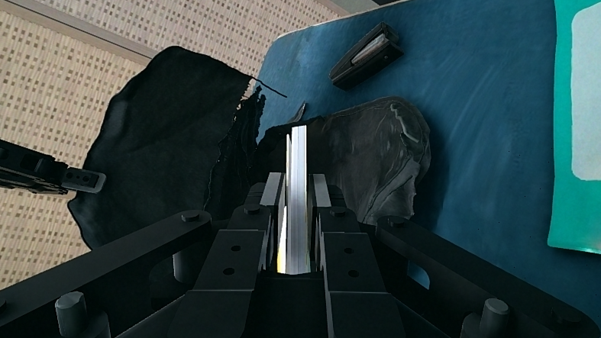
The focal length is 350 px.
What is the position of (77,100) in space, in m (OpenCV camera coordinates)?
(-0.681, -0.213, 1.090)

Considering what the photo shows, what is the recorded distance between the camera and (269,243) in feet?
0.381

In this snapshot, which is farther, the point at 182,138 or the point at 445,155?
the point at 182,138

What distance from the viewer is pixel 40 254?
1108 mm

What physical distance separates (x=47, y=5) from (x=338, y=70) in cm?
97.2

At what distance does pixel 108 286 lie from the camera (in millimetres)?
84

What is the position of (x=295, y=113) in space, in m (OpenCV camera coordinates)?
(-0.007, -0.109, 0.668)

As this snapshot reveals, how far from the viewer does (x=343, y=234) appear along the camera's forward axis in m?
0.092

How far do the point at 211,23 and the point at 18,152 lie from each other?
3.240ft

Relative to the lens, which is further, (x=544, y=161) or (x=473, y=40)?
(x=473, y=40)

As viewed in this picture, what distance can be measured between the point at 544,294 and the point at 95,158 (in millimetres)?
441

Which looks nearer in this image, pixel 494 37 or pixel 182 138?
pixel 494 37

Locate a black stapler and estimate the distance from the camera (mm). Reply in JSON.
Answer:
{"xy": [357, 61], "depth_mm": 494}

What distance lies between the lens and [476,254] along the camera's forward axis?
0.293 meters

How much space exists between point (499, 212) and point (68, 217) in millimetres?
1239

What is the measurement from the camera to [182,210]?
16.37 inches

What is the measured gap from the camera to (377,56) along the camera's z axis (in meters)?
0.446

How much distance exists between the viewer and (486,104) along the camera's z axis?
319 millimetres
